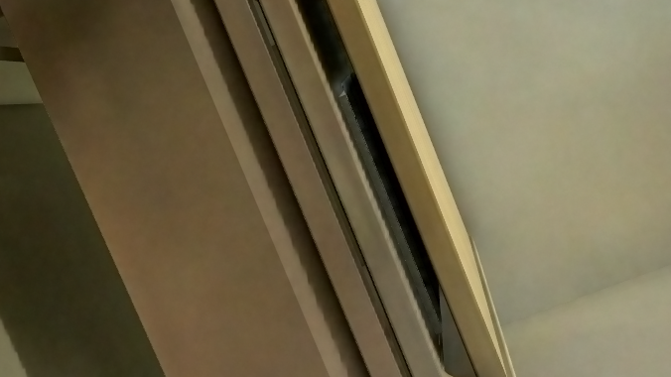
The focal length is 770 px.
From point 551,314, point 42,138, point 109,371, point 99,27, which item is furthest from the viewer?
point 551,314

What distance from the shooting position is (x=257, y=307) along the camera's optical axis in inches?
20.43

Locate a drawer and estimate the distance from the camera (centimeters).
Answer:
[307,47], 49.2 centimeters

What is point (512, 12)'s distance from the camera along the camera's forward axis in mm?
1023

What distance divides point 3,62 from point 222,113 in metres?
0.168

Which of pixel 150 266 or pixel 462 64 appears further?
pixel 462 64

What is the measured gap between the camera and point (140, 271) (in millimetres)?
525

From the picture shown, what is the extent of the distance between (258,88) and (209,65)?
0.035 metres

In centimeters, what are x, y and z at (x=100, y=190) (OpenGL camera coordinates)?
(-15.3, -0.2, -52.1)

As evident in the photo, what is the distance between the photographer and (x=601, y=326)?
890 millimetres

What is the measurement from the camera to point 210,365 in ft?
1.732

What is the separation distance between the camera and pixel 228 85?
51.0cm

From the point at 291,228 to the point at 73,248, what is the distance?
295mm

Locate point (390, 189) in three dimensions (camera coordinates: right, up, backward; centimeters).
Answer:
(4.6, -0.1, -63.8)

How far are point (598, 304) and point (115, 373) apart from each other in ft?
1.968

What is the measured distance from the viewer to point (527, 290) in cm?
104.9

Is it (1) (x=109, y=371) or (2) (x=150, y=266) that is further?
(1) (x=109, y=371)

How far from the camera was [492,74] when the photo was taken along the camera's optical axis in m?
1.032
